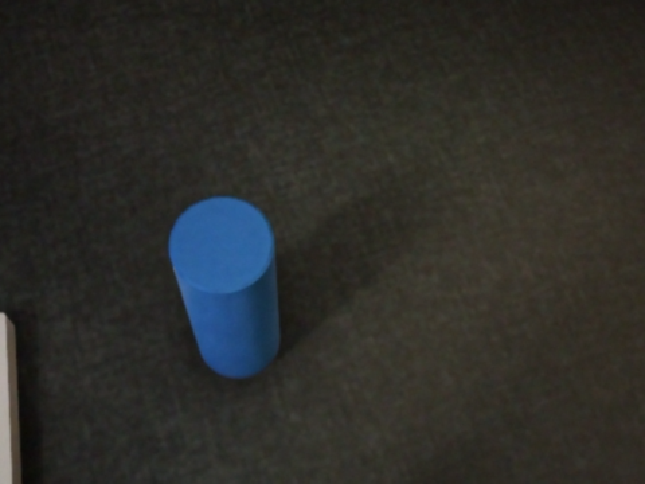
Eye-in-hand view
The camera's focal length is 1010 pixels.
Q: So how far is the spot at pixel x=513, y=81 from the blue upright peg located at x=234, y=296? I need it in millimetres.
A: 99 mm
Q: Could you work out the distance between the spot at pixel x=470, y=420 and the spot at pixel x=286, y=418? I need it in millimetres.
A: 35 mm
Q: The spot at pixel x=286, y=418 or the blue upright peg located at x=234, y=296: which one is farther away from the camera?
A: The spot at pixel x=286, y=418
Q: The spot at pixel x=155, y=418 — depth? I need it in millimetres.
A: 191 mm
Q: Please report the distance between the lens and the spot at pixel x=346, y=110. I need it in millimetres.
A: 218 mm
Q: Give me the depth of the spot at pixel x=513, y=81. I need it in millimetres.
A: 222 mm
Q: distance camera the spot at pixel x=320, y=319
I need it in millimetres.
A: 200 mm
